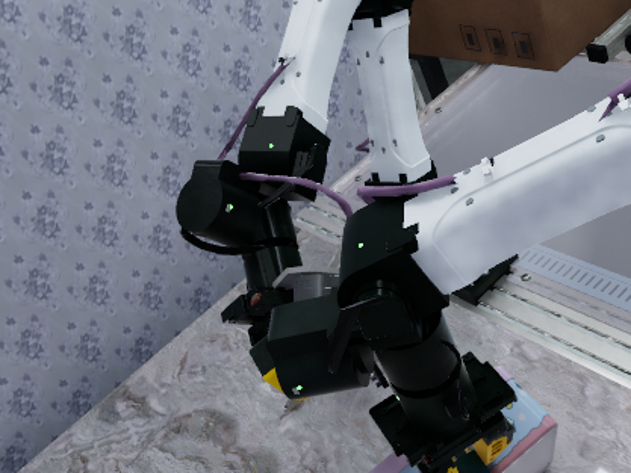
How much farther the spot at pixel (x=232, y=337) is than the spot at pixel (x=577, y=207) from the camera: 69.8 centimetres.
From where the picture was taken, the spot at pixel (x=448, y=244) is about 54.9 centimetres away.
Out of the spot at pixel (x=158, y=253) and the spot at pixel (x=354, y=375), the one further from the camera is the spot at pixel (x=158, y=253).
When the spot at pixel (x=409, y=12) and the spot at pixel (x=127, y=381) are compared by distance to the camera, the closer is the spot at pixel (x=409, y=12).
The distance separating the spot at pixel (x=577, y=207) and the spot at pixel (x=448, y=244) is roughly 8.0 centimetres.
